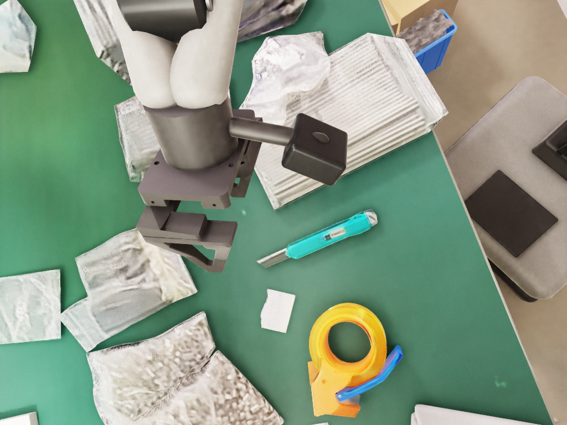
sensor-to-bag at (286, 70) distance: 0.548 m
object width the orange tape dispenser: 0.142 m
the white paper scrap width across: 0.045 m
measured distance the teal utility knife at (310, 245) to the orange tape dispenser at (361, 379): 0.199 m
